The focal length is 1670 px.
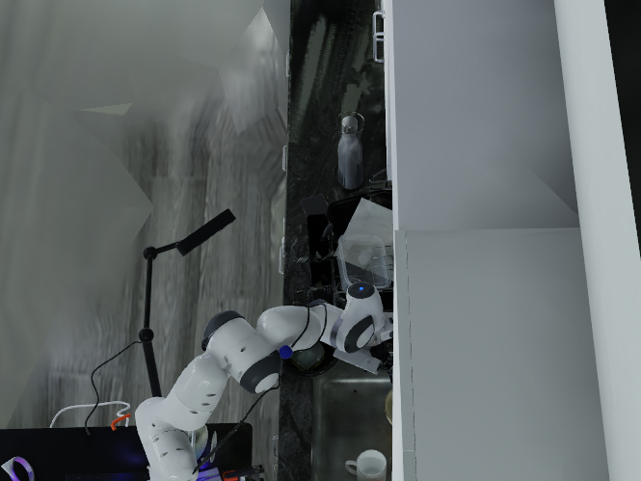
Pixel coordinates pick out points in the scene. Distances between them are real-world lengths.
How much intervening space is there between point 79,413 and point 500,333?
289.0 cm

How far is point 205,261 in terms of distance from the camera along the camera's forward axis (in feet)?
19.152

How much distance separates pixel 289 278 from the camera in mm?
4702

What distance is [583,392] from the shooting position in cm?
273.7

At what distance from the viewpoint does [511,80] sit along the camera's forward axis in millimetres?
3186

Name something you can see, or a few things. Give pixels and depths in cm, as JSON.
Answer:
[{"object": "purple white ring", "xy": [15, 480], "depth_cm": 437.4}, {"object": "bottle", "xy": [349, 164], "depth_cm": 480.6}, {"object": "white mug", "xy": [366, 461], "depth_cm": 444.0}]

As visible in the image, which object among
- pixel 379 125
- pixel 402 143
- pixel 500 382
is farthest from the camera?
pixel 379 125

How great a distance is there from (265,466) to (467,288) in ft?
8.394

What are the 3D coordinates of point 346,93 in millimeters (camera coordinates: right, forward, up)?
(80, 5143, 455)

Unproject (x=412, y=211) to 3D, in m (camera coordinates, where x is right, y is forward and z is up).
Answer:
(0.164, 2.991, 0.052)

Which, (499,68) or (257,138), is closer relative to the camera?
(499,68)

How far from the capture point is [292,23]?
5340 millimetres

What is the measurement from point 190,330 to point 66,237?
61.6 cm

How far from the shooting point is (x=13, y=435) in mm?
4547

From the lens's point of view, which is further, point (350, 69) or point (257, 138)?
point (257, 138)

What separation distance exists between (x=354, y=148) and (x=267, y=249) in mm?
1172

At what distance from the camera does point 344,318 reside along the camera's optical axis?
165.20 inches

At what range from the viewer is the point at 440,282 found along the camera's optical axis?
288.5cm
